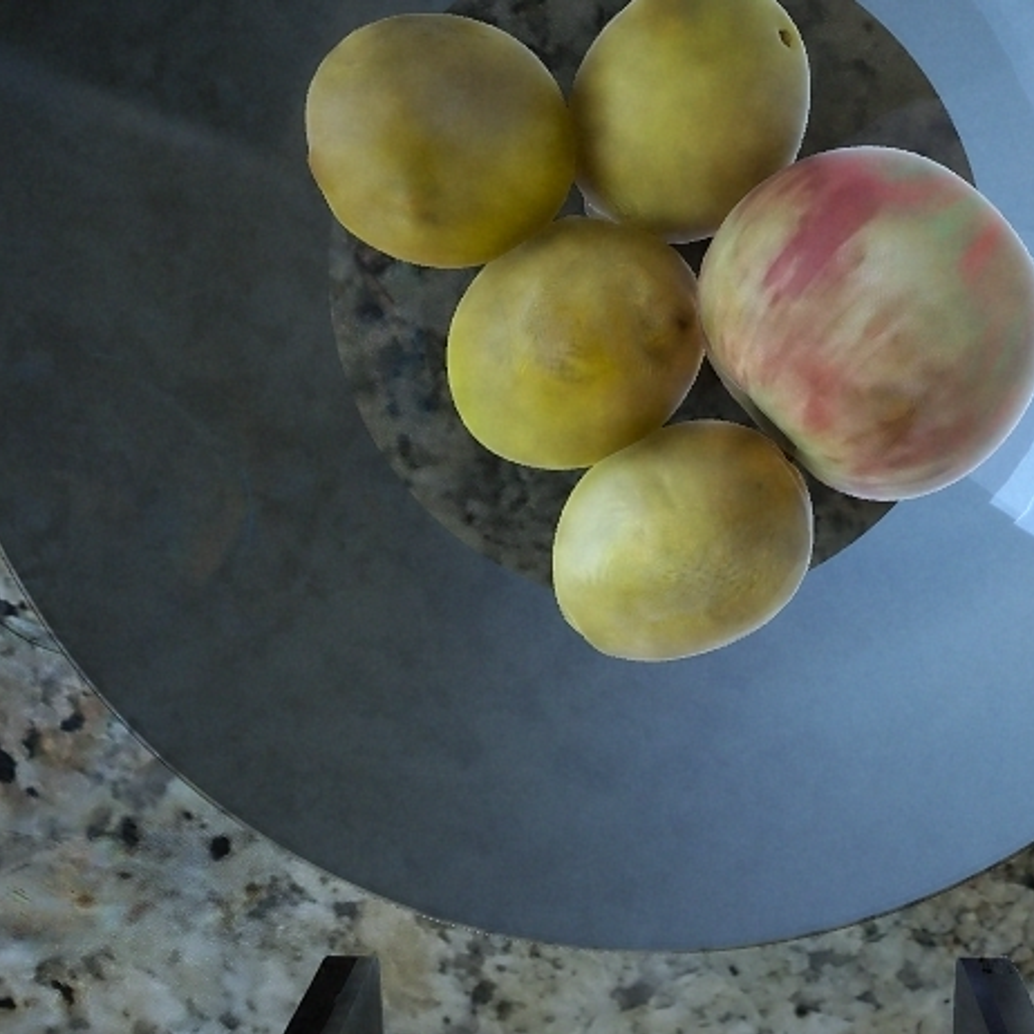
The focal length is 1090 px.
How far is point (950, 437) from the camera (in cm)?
23.7
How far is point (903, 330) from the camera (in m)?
0.224
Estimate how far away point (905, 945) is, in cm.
35.6
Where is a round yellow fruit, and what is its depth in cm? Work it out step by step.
Position in the image: (484, 128)
Endpoints: (307, 141), (572, 141)
Span in the image = 572 - 307 = 265 px
Actual span ≈ 6.0 cm
Depth = focal length × actual span / span in the image = 1090 × 6.0 / 265 = 24.7 cm
